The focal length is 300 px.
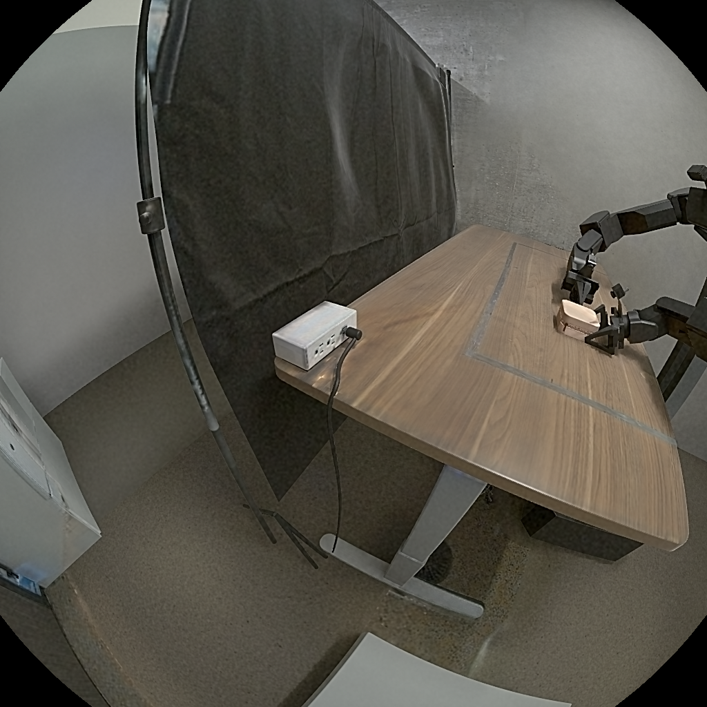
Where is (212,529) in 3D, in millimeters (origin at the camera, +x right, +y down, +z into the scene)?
(-570, 713, 988)

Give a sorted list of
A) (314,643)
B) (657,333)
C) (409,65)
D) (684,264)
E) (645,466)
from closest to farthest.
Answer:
(645,466), (657,333), (314,643), (409,65), (684,264)

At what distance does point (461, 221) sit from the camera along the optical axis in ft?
5.009

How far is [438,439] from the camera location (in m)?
0.363

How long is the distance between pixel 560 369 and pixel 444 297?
1.031 feet

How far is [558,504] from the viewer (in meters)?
0.279

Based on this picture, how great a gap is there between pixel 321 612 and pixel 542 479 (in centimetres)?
93.4

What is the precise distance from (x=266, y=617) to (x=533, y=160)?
2.267 meters

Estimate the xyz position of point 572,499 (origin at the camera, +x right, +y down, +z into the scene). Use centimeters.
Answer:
(27.0, 18.0, 27.4)

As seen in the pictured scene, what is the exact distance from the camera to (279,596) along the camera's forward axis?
80.5cm

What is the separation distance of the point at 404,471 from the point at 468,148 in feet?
5.440

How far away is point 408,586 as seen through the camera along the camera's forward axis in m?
0.824

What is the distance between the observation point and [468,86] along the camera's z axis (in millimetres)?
1067

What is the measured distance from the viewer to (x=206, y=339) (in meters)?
0.440

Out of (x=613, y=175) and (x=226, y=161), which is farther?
(x=613, y=175)

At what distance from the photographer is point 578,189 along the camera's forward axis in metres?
1.054

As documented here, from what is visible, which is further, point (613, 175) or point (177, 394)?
point (177, 394)
